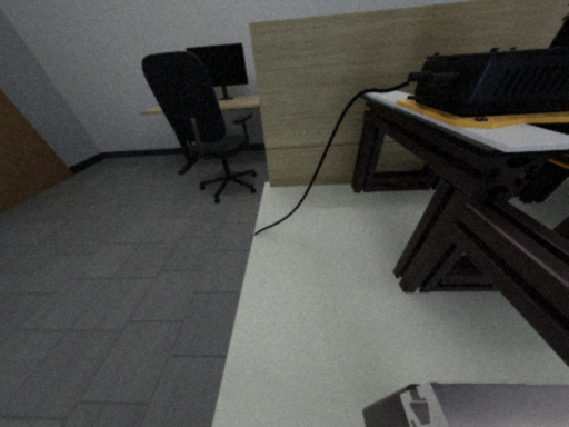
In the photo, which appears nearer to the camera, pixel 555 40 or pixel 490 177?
pixel 490 177

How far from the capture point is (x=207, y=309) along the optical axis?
1007 mm

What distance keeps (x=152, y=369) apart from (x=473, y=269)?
3.904 ft

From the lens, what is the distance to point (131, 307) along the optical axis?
1043mm

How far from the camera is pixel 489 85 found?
0.153 m

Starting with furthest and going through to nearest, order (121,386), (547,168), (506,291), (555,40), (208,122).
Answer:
1. (208,122)
2. (121,386)
3. (547,168)
4. (555,40)
5. (506,291)

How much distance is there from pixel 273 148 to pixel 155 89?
53.75 inches

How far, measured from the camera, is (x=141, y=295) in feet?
3.601

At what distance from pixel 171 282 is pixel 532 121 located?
144.6 centimetres

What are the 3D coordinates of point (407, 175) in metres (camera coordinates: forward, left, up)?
(0.465, -0.311, 0.097)

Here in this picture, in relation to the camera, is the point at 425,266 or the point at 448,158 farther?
the point at 425,266

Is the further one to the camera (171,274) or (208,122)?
(208,122)

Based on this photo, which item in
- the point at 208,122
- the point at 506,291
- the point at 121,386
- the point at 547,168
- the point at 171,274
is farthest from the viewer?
the point at 208,122

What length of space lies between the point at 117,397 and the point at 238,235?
958mm

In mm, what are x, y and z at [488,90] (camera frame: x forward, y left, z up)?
(155, -172, 104)

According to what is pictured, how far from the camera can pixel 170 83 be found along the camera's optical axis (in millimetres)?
1220

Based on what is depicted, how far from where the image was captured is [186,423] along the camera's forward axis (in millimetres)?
687

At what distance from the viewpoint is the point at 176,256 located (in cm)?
131.4

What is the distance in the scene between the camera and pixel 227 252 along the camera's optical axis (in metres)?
1.307

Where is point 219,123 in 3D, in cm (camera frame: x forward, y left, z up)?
(136.5, 48.3, 66.4)

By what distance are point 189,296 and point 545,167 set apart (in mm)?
1405

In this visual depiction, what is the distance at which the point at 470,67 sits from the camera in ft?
0.511

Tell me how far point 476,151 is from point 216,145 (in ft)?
5.954
